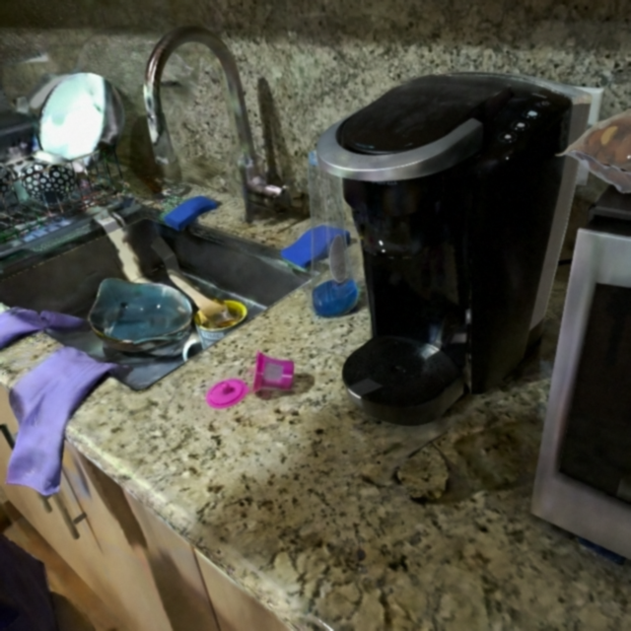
Seen from the camera, the black coffeemaker at (406, 167) lies at a depth of 0.459 metres.
With the purple cloth at (67, 380) set to zero depth, the dish rack at (86, 200) sits at 0.559 metres.
Of the point at (398, 614) and the teal bowl at (127, 314), the lower depth value goes to the point at (398, 614).
The Euclidean distance from the point at (81, 101) to the black coffeemaker at (406, 167) measures 0.994 metres.
Between the wooden spatula at (210, 304) and the point at (140, 403), the one more in the foreground is the point at (140, 403).
The z-distance from the camera to the point at (406, 290) is 0.675 metres.
From the lens, the point at (586, 232) is about 0.342 metres away.
